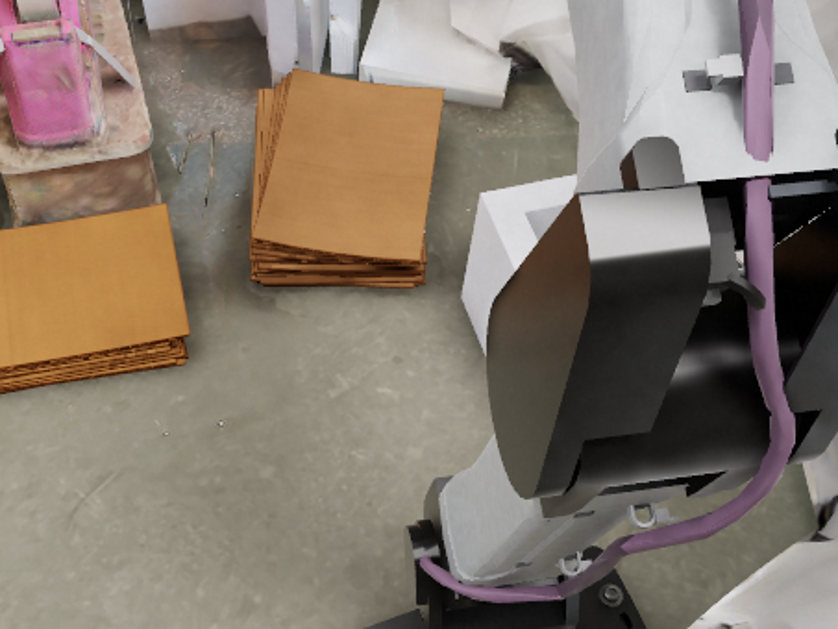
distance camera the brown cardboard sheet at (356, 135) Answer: Close to 87.0 centimetres.
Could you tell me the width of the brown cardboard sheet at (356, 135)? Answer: Somewhere near 12.0 centimetres.
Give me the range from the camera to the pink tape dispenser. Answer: About 76.9 centimetres from the camera.
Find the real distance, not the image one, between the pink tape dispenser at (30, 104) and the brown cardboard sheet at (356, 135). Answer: It's about 23.9 centimetres.
